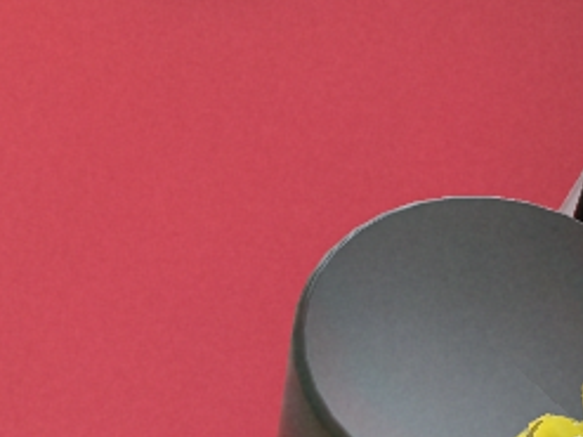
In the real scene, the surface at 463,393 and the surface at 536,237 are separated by 1.6 centimeters, point to point.
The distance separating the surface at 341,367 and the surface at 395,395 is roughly 0.5 centimeters.
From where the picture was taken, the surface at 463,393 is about 51.0 centimeters away.
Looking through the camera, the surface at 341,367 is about 51.0 centimeters away.
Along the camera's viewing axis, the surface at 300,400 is 51.1 centimeters out.
